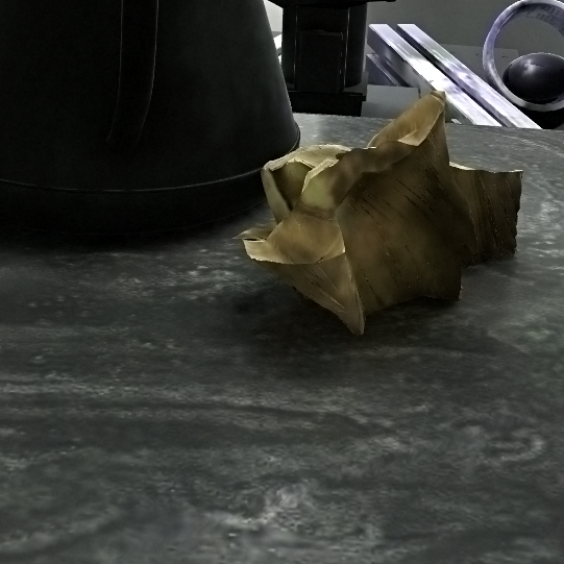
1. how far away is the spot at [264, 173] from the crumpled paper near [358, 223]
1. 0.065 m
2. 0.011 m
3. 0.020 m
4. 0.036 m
4
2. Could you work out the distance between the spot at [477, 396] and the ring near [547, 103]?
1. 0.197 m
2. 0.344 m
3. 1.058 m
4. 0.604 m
4
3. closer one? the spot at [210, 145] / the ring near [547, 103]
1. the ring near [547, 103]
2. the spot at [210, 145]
2
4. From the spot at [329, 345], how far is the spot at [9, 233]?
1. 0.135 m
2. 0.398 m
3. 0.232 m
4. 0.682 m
1
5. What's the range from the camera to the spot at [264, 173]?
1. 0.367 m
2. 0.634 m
1
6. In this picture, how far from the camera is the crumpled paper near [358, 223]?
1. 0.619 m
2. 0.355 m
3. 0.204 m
2
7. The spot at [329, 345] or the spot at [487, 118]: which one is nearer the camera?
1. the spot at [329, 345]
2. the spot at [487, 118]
1
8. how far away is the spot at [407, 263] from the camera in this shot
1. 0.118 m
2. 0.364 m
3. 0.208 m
2
